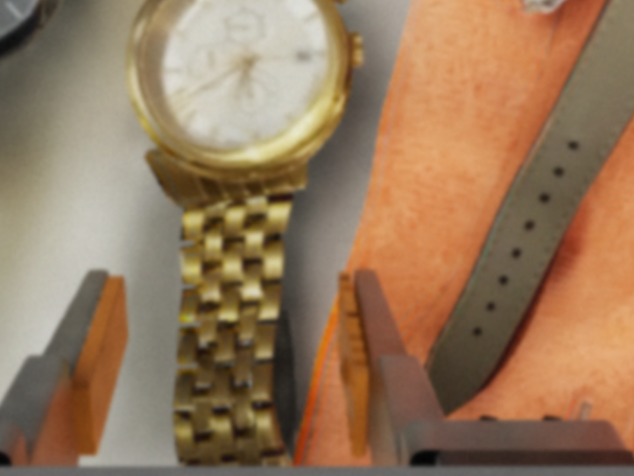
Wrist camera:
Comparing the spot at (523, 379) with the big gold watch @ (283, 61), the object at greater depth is the spot at (523, 379).
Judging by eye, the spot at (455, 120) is 21.1 centimeters from the camera.
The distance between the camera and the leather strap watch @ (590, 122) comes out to 20.6 centimeters.
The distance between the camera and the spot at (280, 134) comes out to 18.7 centimeters.
